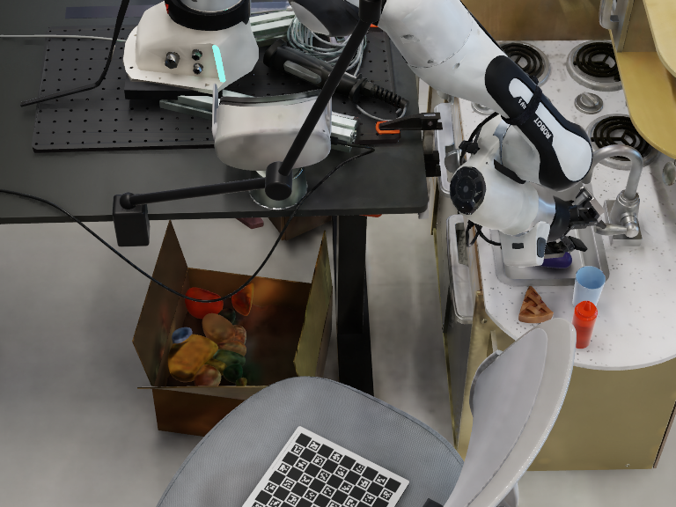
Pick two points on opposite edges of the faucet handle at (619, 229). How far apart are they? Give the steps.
True size ≈ 6.4 cm
Edges: (600, 234), (637, 225)
Apparent size = √((637 - 600)² + (234 - 225)²) = 38 px
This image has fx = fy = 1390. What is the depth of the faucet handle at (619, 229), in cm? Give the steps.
Depth = focal length × true size / apparent size = 1390 × 6.4 / 38 = 234.1 cm
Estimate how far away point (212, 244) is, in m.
3.061
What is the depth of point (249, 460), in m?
2.176
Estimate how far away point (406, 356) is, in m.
2.872
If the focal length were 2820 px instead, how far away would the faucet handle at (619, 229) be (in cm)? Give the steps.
Depth = focal length × true size / apparent size = 2820 × 6.4 / 38 = 474.9 cm
